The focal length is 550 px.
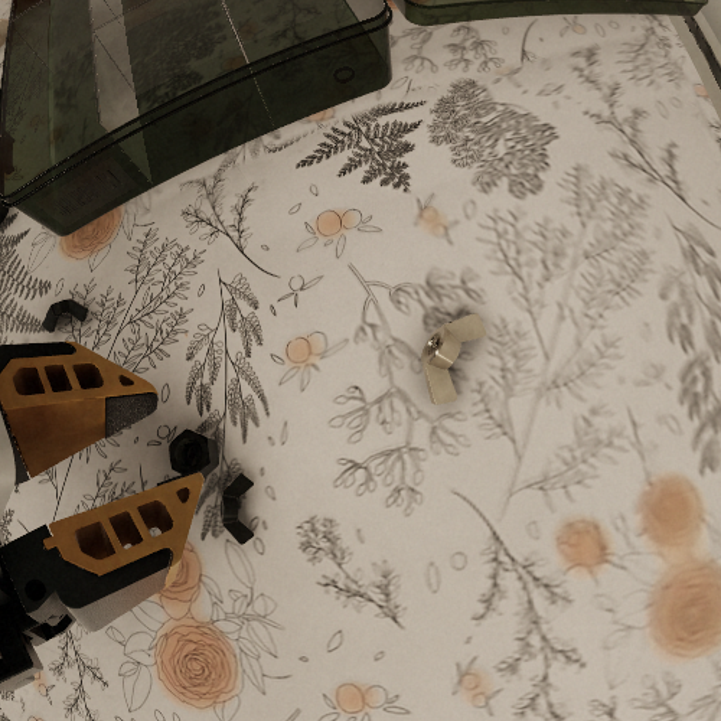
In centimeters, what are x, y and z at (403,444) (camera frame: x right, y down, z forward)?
(1.6, 3.2, 20.6)

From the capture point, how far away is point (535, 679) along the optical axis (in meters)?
0.17

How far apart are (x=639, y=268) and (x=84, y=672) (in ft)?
0.99

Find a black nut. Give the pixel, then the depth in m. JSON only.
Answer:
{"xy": [206, 462], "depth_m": 0.204}

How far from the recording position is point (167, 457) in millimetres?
219

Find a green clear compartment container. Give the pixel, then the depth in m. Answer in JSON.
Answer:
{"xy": [146, 49], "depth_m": 0.247}

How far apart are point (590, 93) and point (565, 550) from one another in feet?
0.70

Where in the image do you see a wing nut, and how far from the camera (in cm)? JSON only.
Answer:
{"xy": [436, 355], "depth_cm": 19.7}

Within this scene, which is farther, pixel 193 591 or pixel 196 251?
pixel 196 251

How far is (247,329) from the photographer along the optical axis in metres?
0.23

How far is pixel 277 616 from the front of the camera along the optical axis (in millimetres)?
196

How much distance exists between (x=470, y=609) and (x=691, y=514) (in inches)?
3.73

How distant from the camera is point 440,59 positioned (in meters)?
0.25

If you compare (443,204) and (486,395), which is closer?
(486,395)

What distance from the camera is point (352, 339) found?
21.9cm

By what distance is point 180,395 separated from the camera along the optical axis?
8.84 inches

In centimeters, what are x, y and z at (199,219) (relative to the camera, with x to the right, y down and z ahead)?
(-7.6, -6.6, 24.6)

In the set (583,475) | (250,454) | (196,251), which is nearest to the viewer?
(583,475)

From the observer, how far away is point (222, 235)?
0.791 feet

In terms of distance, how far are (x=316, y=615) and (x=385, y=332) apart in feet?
0.37
